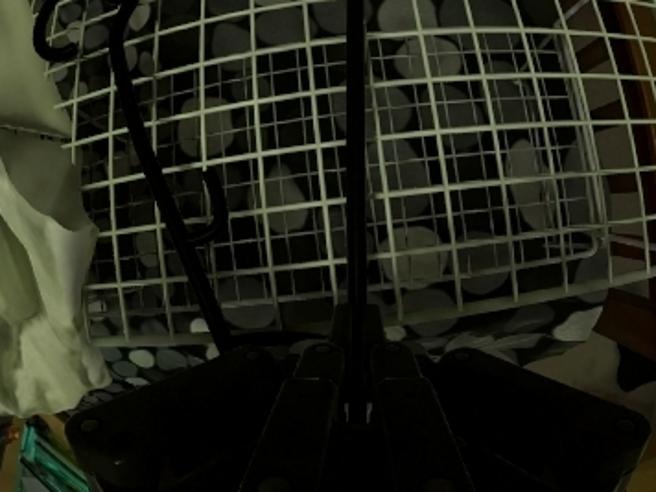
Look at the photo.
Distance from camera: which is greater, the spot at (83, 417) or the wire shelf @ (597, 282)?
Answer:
the wire shelf @ (597, 282)
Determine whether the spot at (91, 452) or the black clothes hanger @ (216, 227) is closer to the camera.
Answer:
the spot at (91, 452)
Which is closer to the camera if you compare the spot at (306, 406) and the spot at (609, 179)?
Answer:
the spot at (306, 406)
